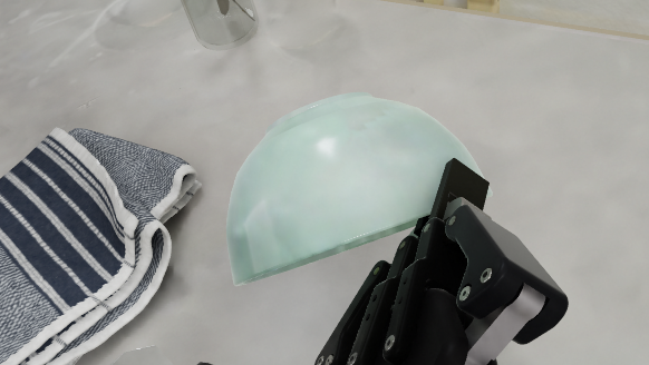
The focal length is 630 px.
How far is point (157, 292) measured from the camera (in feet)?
1.686

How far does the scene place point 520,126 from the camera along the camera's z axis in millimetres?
556

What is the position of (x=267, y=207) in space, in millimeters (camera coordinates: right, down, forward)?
(-26, 12, 289)

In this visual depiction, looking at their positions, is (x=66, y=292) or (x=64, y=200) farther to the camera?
(x=64, y=200)

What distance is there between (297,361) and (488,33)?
0.399m

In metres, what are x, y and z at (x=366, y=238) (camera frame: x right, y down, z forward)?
(0.028, 0.037, 0.414)

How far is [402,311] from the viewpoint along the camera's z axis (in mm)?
225

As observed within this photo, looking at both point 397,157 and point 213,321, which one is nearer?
point 397,157

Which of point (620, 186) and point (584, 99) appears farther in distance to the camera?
point (584, 99)

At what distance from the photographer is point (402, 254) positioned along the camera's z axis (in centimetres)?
26.7

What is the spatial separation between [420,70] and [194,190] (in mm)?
255

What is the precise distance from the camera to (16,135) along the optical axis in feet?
2.305

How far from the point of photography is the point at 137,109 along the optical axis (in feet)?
2.260

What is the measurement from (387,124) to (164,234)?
26.1 centimetres

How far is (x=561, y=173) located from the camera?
511 millimetres

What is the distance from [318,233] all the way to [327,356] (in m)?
0.055

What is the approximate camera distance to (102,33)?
2.674ft
